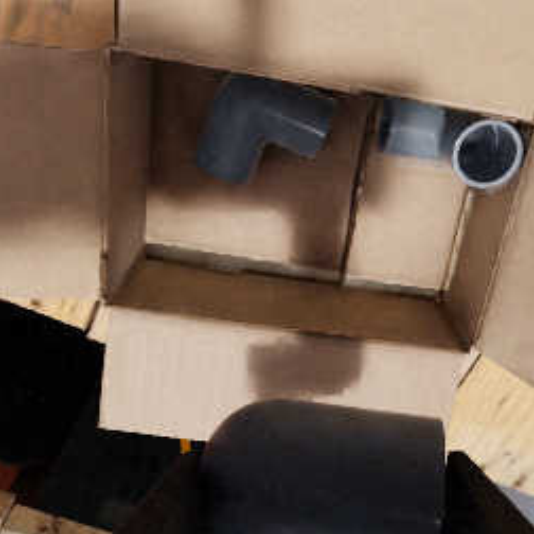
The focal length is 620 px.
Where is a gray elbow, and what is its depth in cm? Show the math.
Location: (234, 123)
Edge pixels: (210, 112), (315, 152)
Span in pixels = √((315 − 210)² + (152 − 112)²) = 112 px
True span ≈ 4.5 cm
Depth = focal length × true span / span in pixels = 620 × 4.5 / 112 = 24.9 cm
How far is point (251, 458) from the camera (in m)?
0.111
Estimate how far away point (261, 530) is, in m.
0.111
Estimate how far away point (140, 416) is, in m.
0.261
